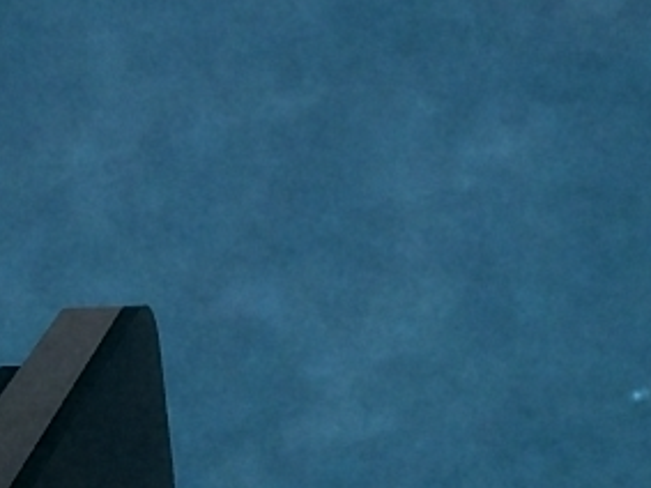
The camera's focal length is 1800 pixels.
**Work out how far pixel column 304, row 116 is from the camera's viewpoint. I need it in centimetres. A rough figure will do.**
38 cm

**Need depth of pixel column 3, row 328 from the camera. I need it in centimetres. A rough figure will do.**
41 cm

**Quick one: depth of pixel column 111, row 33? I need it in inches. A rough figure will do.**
15 in

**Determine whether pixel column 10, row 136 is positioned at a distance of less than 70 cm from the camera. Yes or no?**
yes

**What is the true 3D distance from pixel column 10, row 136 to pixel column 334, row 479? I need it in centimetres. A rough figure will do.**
10 cm

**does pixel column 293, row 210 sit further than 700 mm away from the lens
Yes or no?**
no

